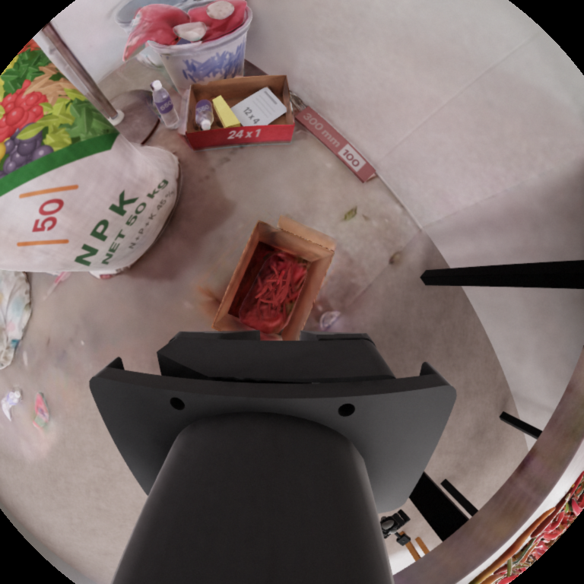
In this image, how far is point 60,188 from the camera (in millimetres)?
247

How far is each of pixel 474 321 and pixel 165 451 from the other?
3.685 feet

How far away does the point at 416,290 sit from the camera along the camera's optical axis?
0.802 m

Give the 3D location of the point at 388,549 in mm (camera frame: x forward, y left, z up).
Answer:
(874, -602, -1597)

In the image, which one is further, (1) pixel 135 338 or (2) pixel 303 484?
(1) pixel 135 338

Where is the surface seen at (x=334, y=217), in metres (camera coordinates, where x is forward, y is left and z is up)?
(0.758, -0.135, 0.233)

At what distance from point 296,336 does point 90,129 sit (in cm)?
56.5

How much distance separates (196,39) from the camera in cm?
39.5

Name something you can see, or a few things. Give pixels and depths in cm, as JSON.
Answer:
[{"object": "white bucket", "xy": [202, 65], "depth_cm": 49.6}, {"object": "long red packet", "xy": [320, 128], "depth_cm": 72.8}, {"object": "clear water bottle", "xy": [166, 109], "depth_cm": 56.5}, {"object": "red chilies", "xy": [265, 307], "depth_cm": 65.8}]

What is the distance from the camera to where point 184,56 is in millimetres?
438

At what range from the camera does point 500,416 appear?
902 millimetres

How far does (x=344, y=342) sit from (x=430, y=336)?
2.956 feet

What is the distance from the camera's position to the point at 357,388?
0.054 meters

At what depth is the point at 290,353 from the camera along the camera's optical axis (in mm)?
73

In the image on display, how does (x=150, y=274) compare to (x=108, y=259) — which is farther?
(x=150, y=274)

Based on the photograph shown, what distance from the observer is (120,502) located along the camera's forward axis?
0.679 m

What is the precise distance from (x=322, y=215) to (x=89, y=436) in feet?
4.074

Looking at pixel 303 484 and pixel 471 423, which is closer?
pixel 303 484
